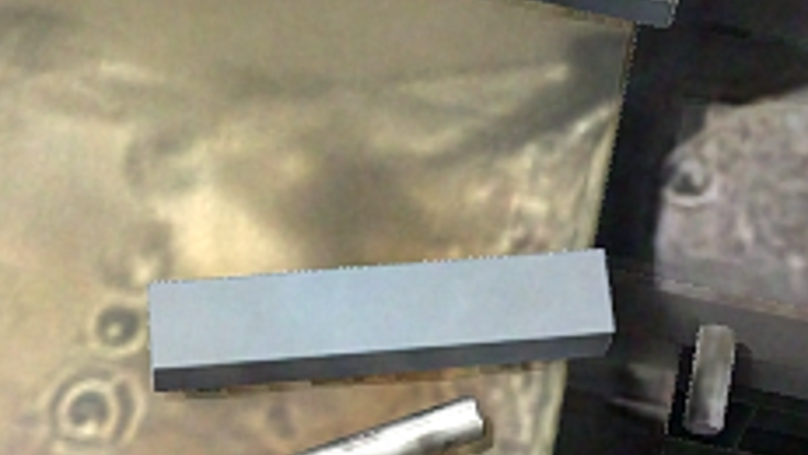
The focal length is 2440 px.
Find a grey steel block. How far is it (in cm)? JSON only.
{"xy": [407, 323], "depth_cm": 53.9}
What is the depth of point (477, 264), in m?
0.55
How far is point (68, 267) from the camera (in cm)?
55.5
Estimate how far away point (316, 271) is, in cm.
54.2
